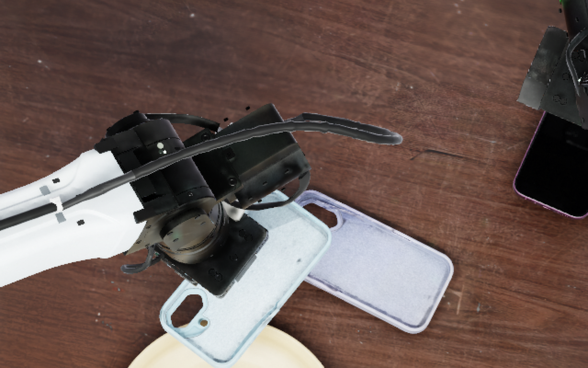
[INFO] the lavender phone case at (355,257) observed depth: 1.57 m
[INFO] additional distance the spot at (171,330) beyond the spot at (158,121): 0.23 m
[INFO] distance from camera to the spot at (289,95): 1.62 m
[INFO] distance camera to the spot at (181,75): 1.62 m
